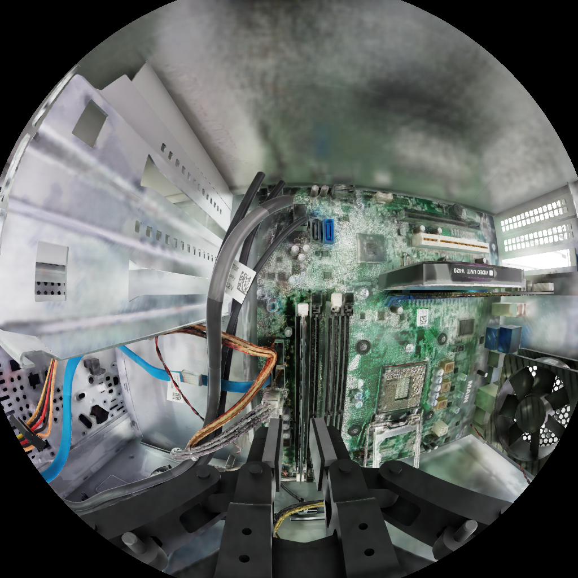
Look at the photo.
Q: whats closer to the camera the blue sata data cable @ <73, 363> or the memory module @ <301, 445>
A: the blue sata data cable
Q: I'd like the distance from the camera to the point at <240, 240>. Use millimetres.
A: about 81 mm
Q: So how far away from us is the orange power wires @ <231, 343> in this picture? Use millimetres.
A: about 106 mm
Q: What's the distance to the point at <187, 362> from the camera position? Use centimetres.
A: about 15.9 cm
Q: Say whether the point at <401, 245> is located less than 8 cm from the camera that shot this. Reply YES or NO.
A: NO
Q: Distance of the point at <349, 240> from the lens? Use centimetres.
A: about 14.8 cm
